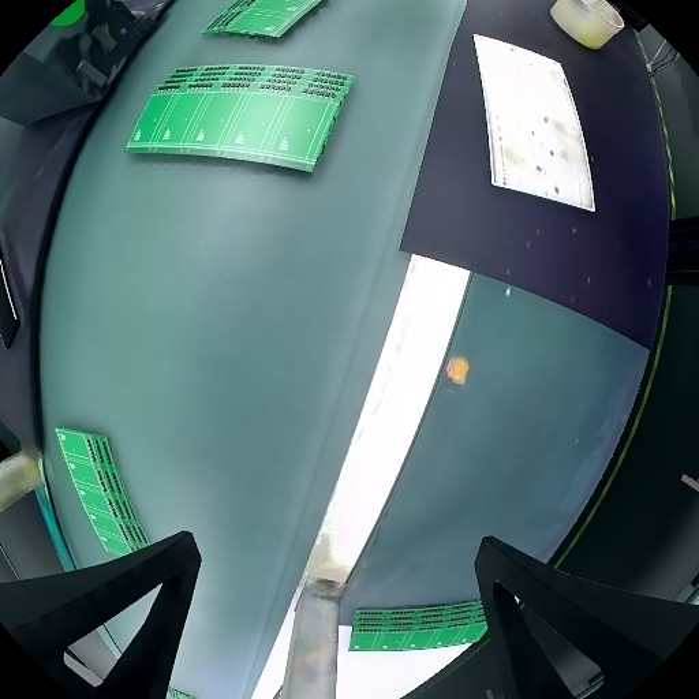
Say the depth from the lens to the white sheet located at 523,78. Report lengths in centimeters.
17.6 centimetres
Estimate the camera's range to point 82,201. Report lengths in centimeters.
20.9 centimetres
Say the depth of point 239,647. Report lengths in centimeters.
31.3 centimetres
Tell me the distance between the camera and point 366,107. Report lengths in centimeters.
19.8 centimetres
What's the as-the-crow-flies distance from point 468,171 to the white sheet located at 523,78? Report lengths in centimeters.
14.2 centimetres
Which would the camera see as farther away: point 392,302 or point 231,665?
point 231,665
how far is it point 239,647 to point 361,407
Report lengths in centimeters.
50.0 centimetres
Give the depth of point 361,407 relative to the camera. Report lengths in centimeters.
23.8 centimetres
